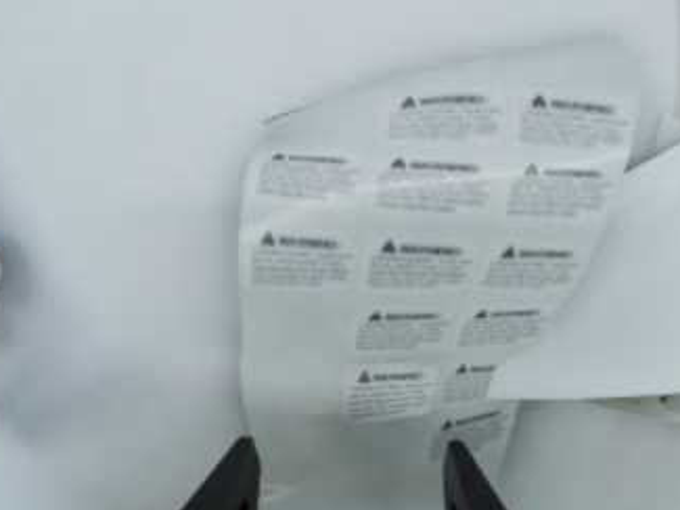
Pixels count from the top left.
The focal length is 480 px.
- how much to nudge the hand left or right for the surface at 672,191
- Right 99 mm.
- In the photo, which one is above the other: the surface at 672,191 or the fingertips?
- The surface at 672,191.
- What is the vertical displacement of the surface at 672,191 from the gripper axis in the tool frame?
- Up 47 mm.
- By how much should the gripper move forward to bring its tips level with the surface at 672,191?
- Approx. 50 mm.
